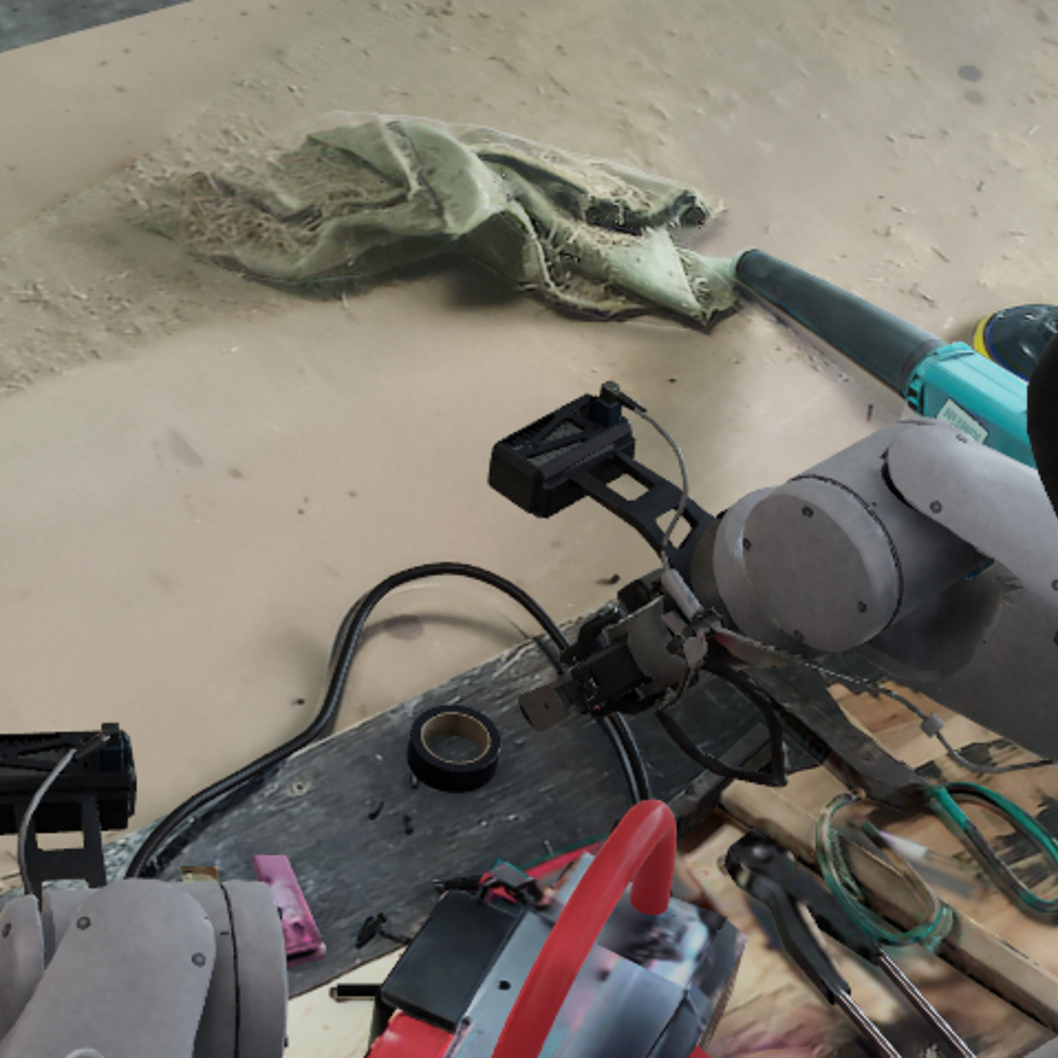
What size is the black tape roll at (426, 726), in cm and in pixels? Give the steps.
Actual span: about 4.8 cm
Edges: (407, 749), (499, 749)
Span in pixels = 499 - 407 = 92 px
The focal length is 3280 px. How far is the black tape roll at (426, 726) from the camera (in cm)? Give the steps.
Distance from the camera = focal length * actual span / span in pixels = 3280 * 4.8 / 92 = 171.1 cm
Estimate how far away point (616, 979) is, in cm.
151.3
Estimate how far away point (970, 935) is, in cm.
166.4
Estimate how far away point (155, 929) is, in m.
1.153
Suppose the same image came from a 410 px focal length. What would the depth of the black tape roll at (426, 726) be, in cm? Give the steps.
Distance from the camera = focal length * actual span / span in pixels = 410 * 4.8 / 92 = 21.4 cm
